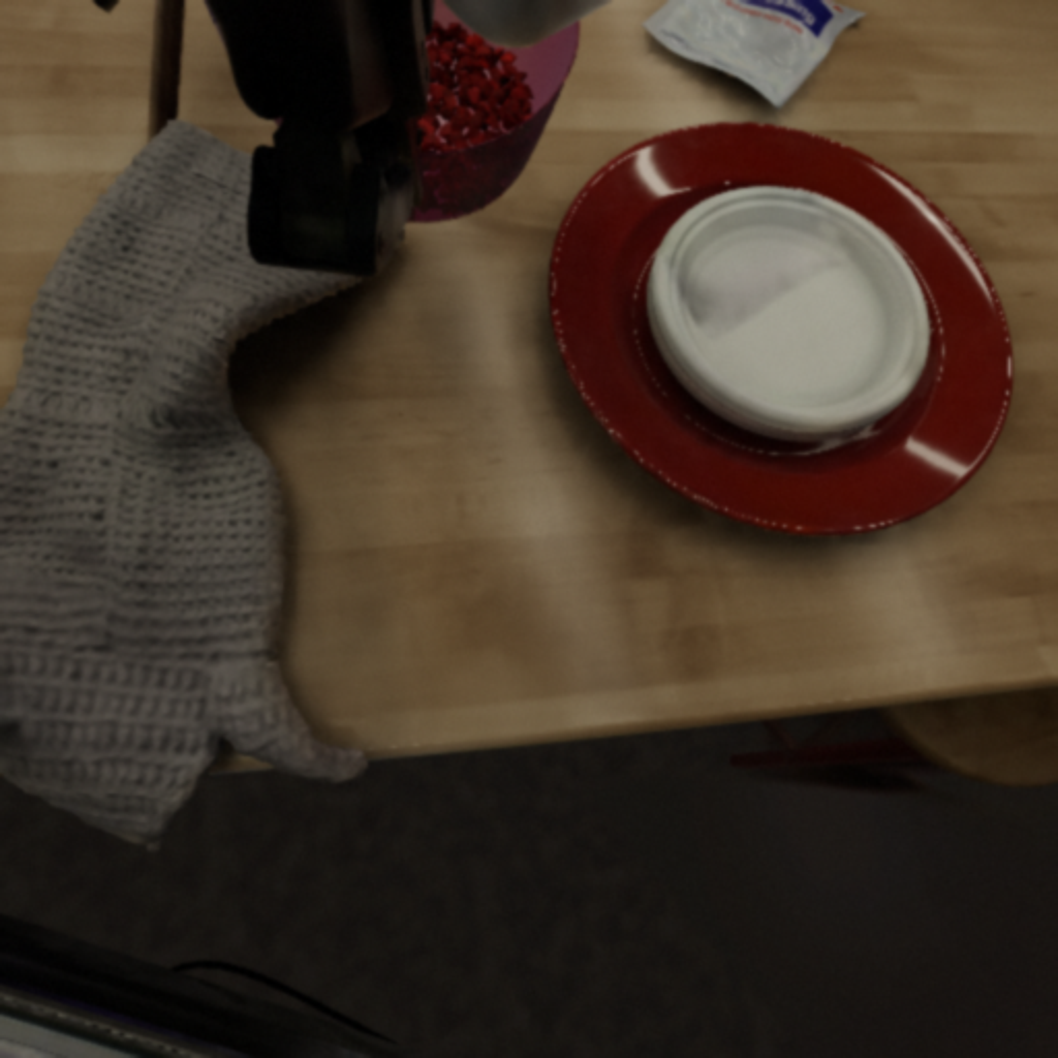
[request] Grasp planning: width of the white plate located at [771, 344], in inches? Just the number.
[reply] 6.0
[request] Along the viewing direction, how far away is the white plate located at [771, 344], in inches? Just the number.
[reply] 13.8
